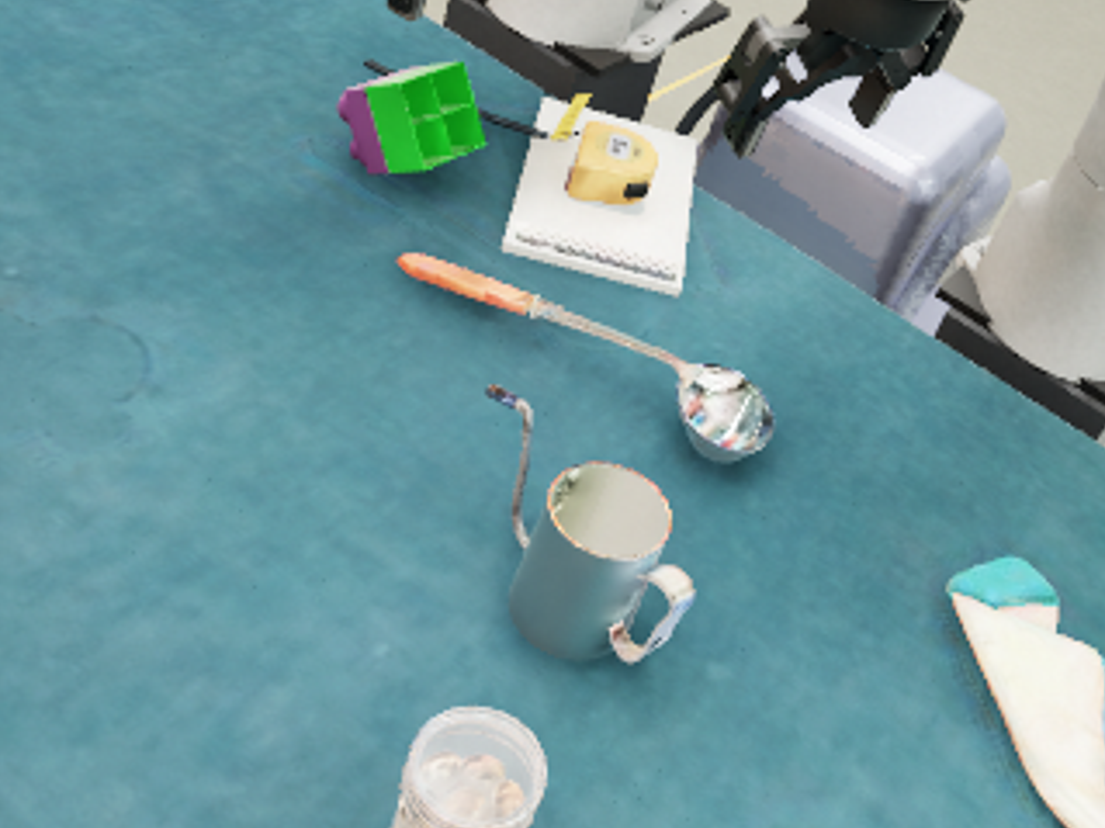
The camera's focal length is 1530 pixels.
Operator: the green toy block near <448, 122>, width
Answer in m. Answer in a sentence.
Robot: A grasp on the green toy block near <448, 122> requires a jaw opening of about 0.069 metres.
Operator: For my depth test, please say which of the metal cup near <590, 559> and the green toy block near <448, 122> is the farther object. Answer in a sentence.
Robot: Out of the metal cup near <590, 559> and the green toy block near <448, 122>, the one further from the camera is the green toy block.
